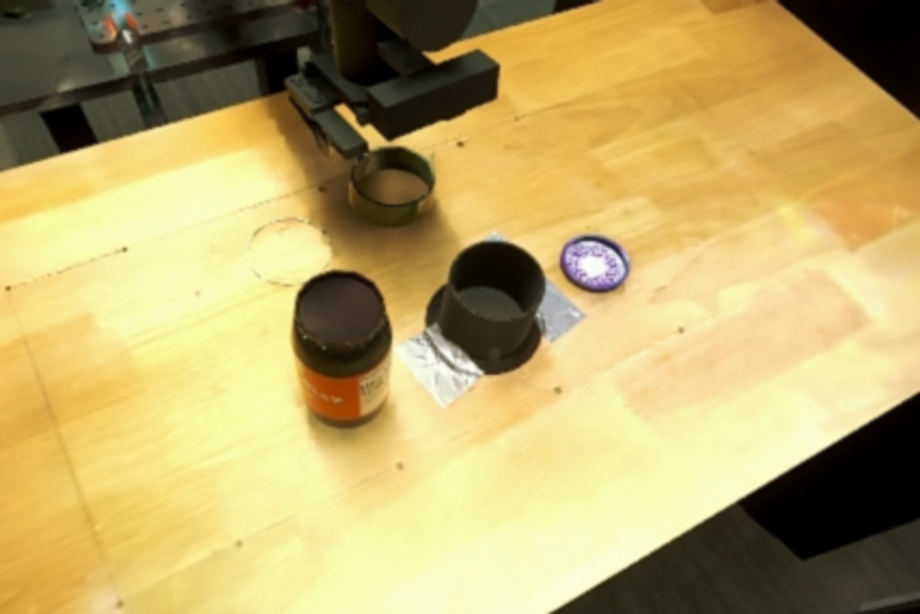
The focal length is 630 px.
I'd like to know the width of the jelly jar at (341,337). (Unit: centimetres) Answer: About 6.7 cm.
Distance of the jelly jar at (341,337) relative to the tape roll at (403,214), in centimetres? Answer: About 23.6 cm.
The tape roll — depth, in centimetres? Answer: Around 60.3 cm.
